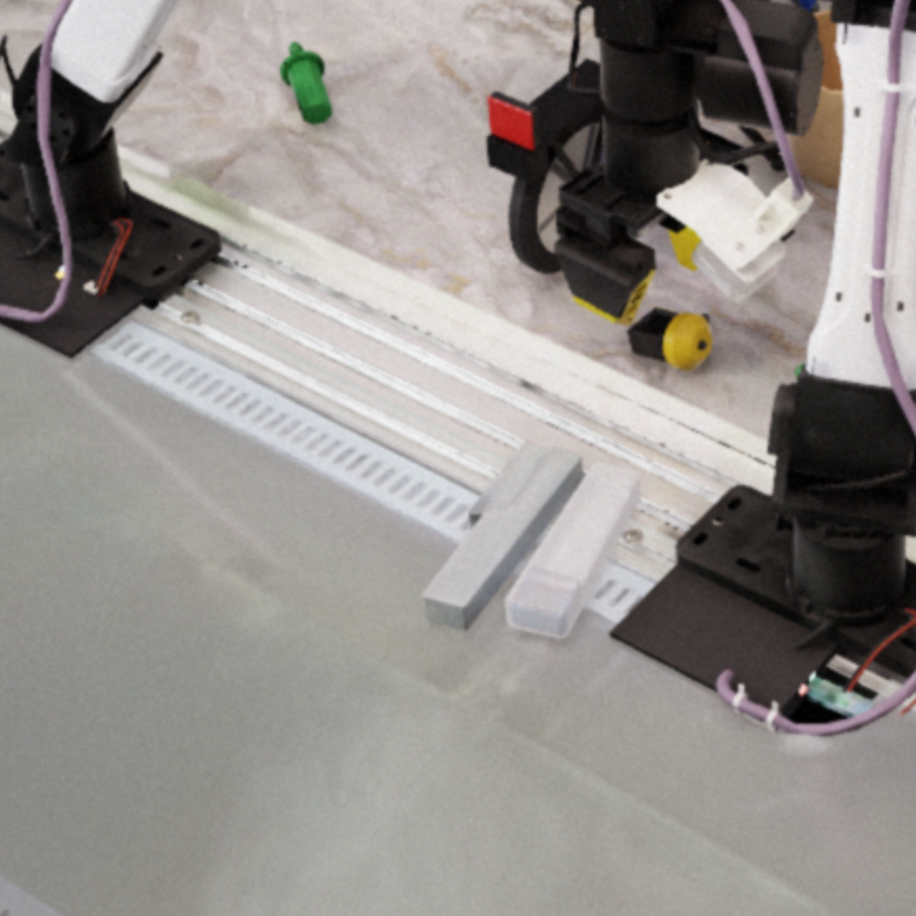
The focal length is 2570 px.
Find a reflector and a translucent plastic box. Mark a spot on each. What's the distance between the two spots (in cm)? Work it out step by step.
Reflector: at (525, 118), depth: about 156.5 cm
Translucent plastic box: at (576, 565), depth: about 145.3 cm
Offset in the image plane: about 26.4 cm
Depth offset = 156.5 - 145.3 = 11.2 cm
Total distance = sqrt(offset in the image plane^2 + depth offset^2) = sqrt(26.4^2 + 11.2^2) = 28.7 cm
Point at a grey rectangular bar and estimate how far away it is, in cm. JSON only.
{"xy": [502, 542], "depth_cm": 147.0}
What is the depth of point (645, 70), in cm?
145.8
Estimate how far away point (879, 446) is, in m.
1.37
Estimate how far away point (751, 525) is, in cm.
149.2
